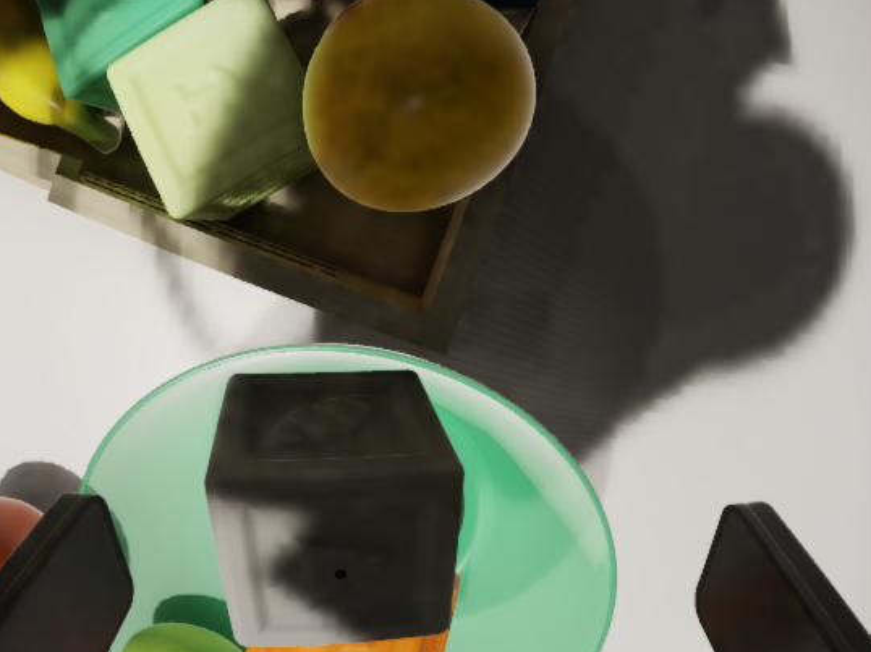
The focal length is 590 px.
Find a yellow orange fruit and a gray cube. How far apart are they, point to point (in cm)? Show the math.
Yellow orange fruit: at (395, 70), depth ≈ 11.6 cm
Gray cube: at (369, 560), depth ≈ 11.5 cm
Gap in the image plane ≈ 10.4 cm
Depth gap = 11.6 - 11.5 = 0.1 cm
Total distance = √(gap in the image plane² + depth gap²) = √(10.4² + 0.1²) = 10.4 cm
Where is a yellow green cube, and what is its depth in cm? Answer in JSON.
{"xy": [242, 144], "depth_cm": 15.4}
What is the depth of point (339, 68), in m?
0.122
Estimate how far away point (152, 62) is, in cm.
15.2
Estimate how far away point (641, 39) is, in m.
0.213
